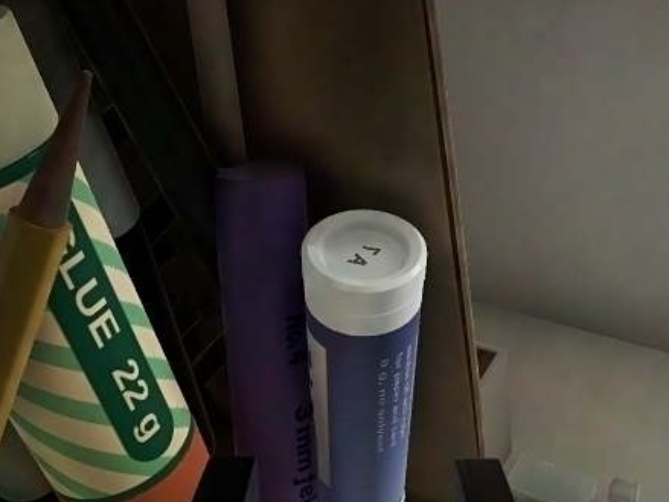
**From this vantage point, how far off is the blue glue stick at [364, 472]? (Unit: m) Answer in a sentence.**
In camera coordinates, the blue glue stick at [364, 472] has a depth of 0.167 m.

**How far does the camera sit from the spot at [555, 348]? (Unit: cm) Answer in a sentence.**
The spot at [555, 348] sits 188.9 cm from the camera.

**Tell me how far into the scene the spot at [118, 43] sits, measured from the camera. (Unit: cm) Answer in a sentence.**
The depth of the spot at [118, 43] is 12.7 cm.

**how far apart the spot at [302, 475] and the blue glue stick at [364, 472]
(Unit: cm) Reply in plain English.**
Straight-line distance, the spot at [302, 475] to the blue glue stick at [364, 472]: 1.4 cm.

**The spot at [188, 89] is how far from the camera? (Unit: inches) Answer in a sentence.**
The estimated depth of the spot at [188, 89] from the camera is 6.5 in.

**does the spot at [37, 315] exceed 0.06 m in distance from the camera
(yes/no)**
yes

